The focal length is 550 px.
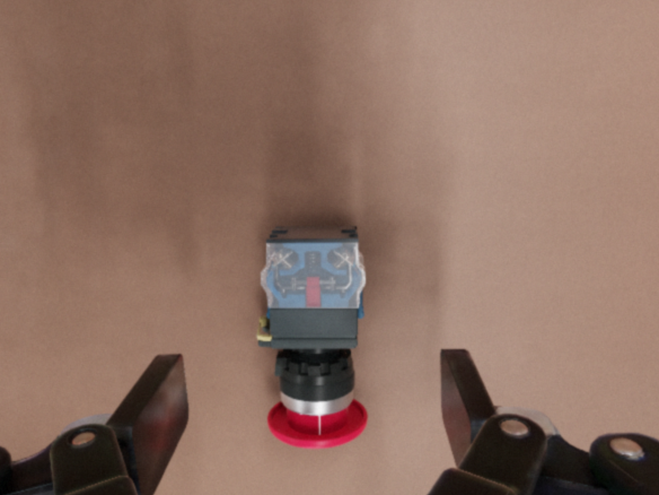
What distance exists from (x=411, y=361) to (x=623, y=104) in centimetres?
12.9

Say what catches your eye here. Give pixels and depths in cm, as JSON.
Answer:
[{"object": "red button", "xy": [312, 372], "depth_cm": 19.9}]

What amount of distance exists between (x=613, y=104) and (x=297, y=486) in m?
0.206

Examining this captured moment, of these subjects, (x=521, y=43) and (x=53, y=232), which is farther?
(x=53, y=232)

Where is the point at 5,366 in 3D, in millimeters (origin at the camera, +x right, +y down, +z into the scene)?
(-140, 51, 238)

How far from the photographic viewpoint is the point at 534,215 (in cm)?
21.4

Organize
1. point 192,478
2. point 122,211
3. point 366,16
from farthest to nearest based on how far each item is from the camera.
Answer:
point 192,478 > point 122,211 > point 366,16

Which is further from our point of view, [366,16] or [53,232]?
[53,232]

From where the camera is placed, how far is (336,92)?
203 millimetres

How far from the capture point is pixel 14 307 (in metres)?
0.230

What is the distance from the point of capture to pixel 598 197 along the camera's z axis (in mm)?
211

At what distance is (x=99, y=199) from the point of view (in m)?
0.216

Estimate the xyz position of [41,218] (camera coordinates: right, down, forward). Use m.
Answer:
(-0.117, -0.012, 0.219)

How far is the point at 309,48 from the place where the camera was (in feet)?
0.651

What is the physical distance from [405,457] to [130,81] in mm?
193

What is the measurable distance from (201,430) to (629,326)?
18.5cm

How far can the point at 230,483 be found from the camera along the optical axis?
0.250 meters

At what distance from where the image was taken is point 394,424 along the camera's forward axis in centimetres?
24.0
